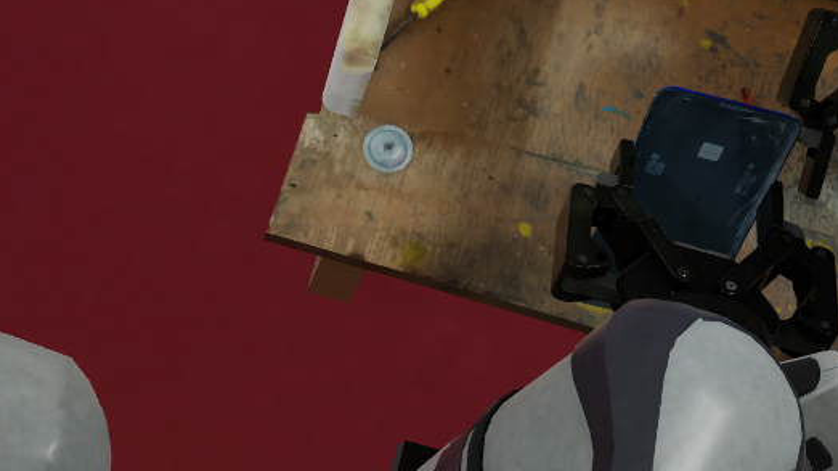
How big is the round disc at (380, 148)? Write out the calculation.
True size: about 3.0 cm
Opposite edges: (363, 148), (412, 148)
Size in the image = 412 - 363 = 49 px
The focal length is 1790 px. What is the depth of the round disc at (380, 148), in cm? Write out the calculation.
Distance = focal length * true size / size in the image = 1790 * 3.0 / 49 = 109.6 cm
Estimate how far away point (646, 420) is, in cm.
62.5
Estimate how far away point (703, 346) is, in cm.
64.9
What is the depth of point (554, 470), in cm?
65.0
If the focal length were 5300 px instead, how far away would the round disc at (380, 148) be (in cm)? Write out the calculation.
Distance = focal length * true size / size in the image = 5300 * 3.0 / 49 = 324.5 cm
